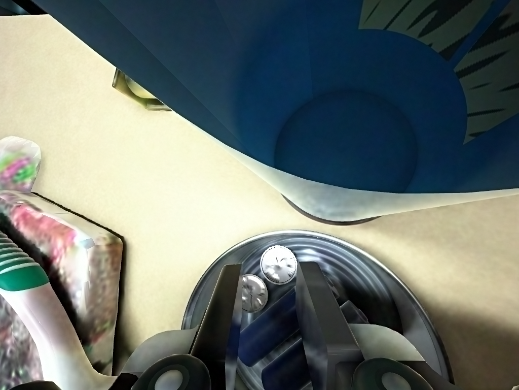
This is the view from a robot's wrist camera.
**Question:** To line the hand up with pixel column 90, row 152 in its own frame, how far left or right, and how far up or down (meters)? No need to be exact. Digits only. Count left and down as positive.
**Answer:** +0.12, -0.05

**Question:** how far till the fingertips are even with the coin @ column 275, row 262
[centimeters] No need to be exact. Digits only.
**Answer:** 3

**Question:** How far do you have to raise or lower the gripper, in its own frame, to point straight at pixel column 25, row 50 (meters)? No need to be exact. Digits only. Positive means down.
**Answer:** -0.13

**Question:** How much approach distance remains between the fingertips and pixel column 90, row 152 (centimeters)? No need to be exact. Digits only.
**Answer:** 9

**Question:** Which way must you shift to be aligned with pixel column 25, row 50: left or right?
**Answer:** left

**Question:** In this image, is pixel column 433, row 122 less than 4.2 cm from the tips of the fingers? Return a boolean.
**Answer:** false

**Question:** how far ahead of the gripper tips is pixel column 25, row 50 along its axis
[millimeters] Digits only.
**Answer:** 146

